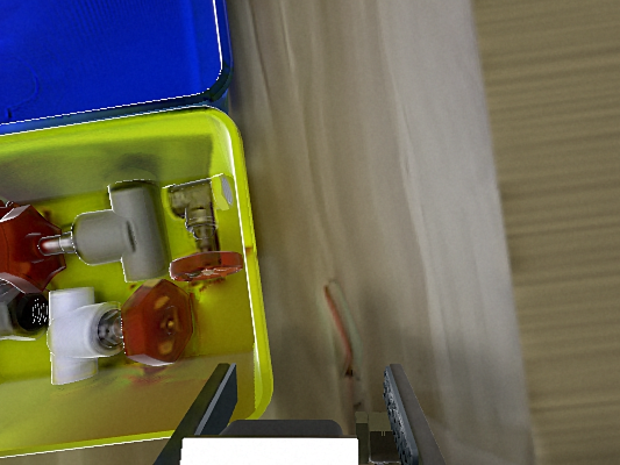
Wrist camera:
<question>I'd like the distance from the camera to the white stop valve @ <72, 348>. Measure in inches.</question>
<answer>The white stop valve @ <72, 348> is at a depth of 9.2 inches.</answer>
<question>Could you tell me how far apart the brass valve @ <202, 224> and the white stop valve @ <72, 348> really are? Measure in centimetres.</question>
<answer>In the real scene, the brass valve @ <202, 224> and the white stop valve @ <72, 348> are separated by 11.9 centimetres, point to point.</answer>
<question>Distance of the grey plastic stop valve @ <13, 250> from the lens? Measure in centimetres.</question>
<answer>From the viewpoint of this photo, the grey plastic stop valve @ <13, 250> is 23.2 centimetres away.</answer>
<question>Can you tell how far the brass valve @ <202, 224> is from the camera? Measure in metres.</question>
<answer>Relative to the camera, the brass valve @ <202, 224> sits at a depth of 0.239 metres.</answer>
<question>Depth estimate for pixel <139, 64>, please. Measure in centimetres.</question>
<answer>Pixel <139, 64> has a depth from the camera of 27.9 centimetres.</answer>
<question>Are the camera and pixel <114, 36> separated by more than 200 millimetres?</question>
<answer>Yes</answer>
